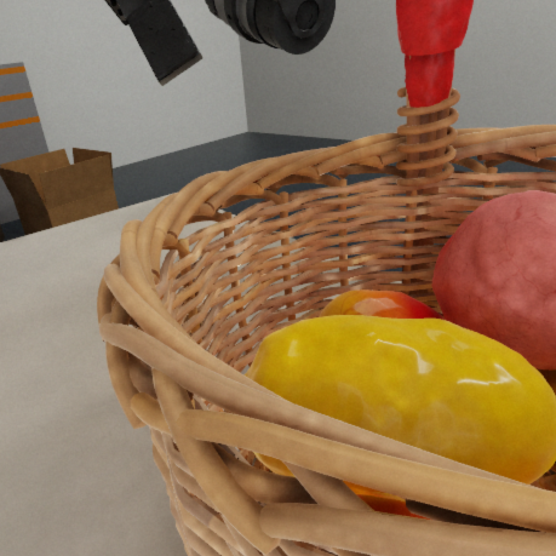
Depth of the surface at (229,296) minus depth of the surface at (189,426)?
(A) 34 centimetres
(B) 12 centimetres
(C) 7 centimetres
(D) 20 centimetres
(B) 12 centimetres
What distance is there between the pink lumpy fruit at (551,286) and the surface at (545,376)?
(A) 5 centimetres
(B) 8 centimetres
(A) 5 centimetres
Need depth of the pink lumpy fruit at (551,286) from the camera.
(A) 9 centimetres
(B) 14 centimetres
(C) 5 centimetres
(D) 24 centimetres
(B) 14 centimetres
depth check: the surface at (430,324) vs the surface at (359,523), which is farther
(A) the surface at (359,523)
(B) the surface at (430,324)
(B) the surface at (430,324)
